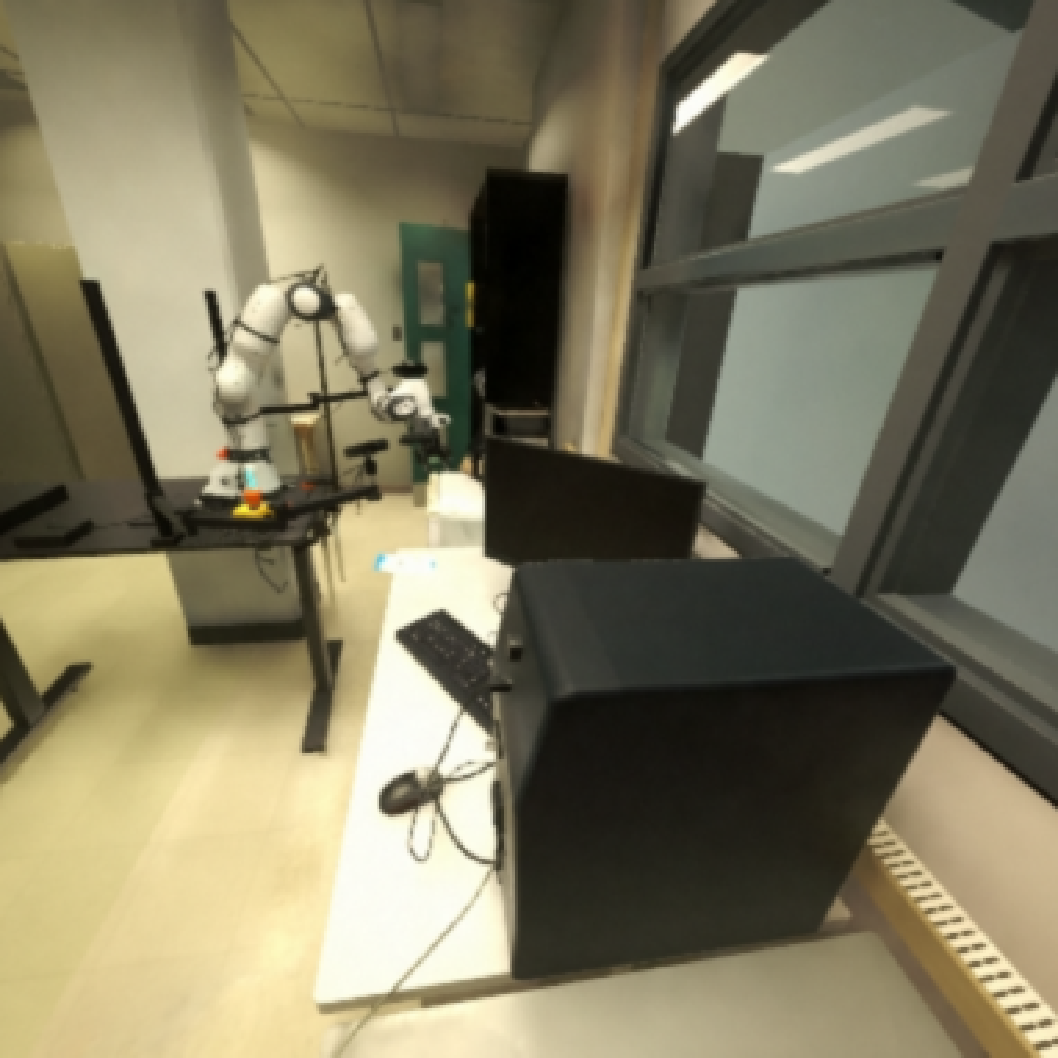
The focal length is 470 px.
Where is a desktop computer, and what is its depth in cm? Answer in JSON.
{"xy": [801, 727], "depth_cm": 46.9}
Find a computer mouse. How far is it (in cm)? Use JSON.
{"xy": [391, 804], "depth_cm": 79.2}
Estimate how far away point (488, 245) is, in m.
1.792
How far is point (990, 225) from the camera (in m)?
0.530
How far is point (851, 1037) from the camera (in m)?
0.567
